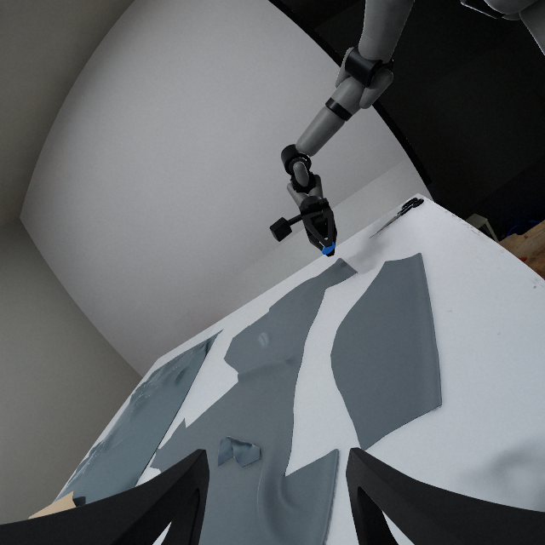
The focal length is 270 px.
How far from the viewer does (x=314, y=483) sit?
0.811 feet

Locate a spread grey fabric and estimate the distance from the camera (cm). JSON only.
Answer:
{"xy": [164, 394], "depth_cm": 78.9}

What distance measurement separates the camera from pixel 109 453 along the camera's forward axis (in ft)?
1.855

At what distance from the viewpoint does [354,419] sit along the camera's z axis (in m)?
0.298

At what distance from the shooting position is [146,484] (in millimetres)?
47

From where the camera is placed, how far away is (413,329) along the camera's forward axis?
0.356 meters

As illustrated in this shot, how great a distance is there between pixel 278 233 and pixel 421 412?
18.34 inches

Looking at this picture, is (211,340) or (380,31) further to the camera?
(211,340)

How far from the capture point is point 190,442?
19.08 inches

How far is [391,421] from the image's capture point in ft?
0.848

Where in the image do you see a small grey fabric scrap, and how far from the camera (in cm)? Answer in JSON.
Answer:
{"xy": [228, 450], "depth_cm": 39.2}

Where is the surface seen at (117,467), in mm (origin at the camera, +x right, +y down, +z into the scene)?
(-396, 498, 499)

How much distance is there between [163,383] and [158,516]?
94.5 centimetres

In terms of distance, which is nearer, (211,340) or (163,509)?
(163,509)

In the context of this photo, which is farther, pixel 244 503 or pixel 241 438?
pixel 241 438

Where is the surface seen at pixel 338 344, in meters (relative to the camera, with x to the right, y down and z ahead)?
(0.116, 0.126, 0.462)

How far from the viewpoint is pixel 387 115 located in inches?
44.27

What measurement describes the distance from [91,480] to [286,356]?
62.6 centimetres

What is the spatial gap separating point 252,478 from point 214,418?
0.229 m
